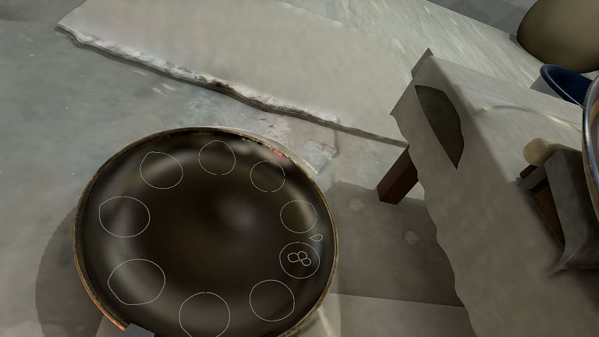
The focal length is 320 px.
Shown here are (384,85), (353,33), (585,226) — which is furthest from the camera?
(353,33)

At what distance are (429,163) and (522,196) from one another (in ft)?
0.51

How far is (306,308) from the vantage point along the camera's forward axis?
15.07 inches

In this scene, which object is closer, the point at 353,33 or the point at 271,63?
the point at 271,63

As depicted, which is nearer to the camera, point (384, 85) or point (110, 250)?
point (110, 250)

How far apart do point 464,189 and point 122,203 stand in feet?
1.36

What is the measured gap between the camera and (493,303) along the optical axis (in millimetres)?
314

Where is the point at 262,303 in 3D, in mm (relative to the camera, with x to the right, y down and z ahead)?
(-44, 162, 385)

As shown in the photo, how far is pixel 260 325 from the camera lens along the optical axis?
1.185ft

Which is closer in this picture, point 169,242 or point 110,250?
point 110,250

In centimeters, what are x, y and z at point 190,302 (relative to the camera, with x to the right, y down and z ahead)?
(-12.2, 15.0, 35.9)

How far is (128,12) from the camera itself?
0.76 m

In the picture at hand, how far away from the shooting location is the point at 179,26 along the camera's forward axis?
79.3 centimetres

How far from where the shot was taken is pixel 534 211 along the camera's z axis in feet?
0.96

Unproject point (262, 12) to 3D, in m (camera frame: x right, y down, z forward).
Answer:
(-0.118, -0.497, 1.020)

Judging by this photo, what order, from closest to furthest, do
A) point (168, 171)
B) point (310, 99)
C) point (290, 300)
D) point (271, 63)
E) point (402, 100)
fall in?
point (290, 300), point (168, 171), point (402, 100), point (310, 99), point (271, 63)

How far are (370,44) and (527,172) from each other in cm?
94.5

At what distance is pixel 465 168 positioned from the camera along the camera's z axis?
381 millimetres

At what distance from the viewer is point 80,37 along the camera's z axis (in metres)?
0.64

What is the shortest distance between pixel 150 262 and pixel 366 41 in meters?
1.05

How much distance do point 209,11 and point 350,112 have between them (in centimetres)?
50.1

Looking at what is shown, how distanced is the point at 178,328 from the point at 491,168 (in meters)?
0.37

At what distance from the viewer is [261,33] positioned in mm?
921
